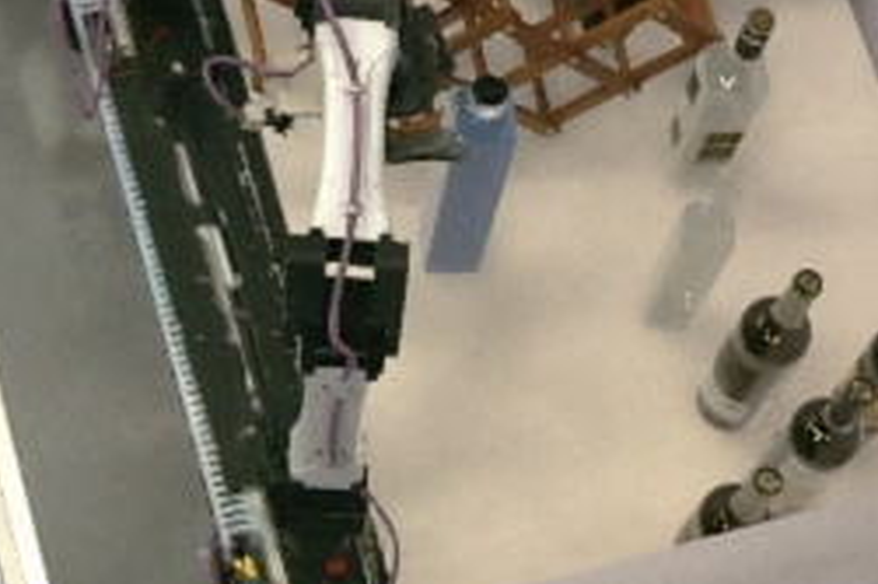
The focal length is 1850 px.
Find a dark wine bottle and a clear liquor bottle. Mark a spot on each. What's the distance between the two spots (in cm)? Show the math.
Dark wine bottle: pixel (746, 354), depth ≈ 178.1 cm
Clear liquor bottle: pixel (736, 85), depth ≈ 184.2 cm
Offset across the image ≈ 27.5 cm
Depth offset = 184.2 - 178.1 = 6.1 cm
Distance = sqrt(offset across the image^2 + depth offset^2) = sqrt(27.5^2 + 6.1^2) = 28.2 cm
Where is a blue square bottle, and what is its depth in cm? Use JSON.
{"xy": [463, 232], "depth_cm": 184.4}
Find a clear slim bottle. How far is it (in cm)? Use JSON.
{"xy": [683, 278], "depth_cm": 184.5}
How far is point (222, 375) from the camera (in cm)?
184.0
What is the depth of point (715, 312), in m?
1.987
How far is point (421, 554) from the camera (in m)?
1.831
